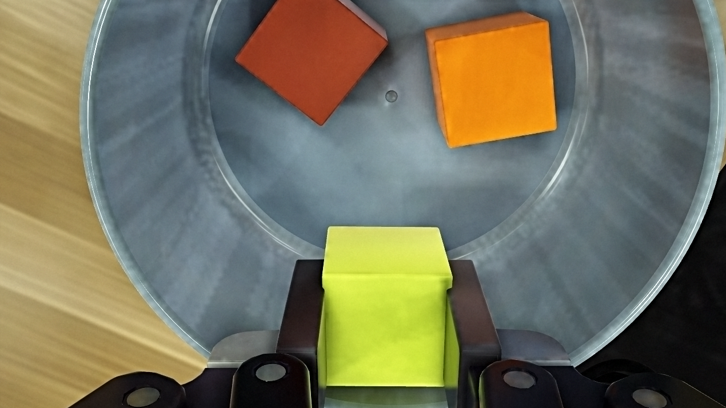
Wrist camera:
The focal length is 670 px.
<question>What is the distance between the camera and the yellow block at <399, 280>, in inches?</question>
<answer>It's about 5 inches away.</answer>
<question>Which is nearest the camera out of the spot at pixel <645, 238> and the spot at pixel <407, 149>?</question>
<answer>Looks like the spot at pixel <645, 238>.</answer>
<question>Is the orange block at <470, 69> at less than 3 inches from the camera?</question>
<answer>No.</answer>
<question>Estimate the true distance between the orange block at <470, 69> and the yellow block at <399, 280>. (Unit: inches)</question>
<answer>~2 inches</answer>
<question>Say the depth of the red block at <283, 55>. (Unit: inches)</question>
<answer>Depth: 6 inches.</answer>
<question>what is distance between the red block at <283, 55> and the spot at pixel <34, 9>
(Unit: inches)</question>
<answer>Looks like 3 inches.</answer>
